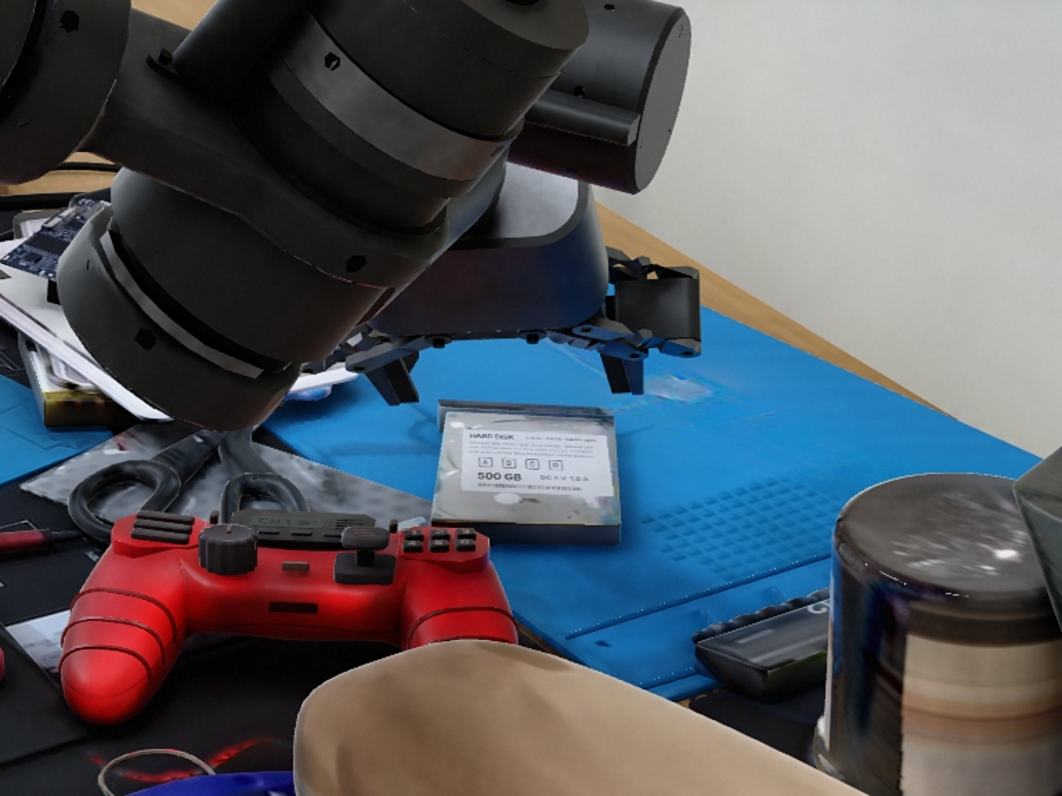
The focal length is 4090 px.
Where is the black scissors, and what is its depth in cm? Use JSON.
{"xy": [165, 482], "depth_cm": 161.8}
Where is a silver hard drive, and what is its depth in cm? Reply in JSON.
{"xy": [557, 482], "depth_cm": 162.3}
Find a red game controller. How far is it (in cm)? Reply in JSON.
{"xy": [122, 636], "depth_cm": 146.6}
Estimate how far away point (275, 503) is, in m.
1.62
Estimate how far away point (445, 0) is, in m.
0.94
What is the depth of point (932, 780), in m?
1.41
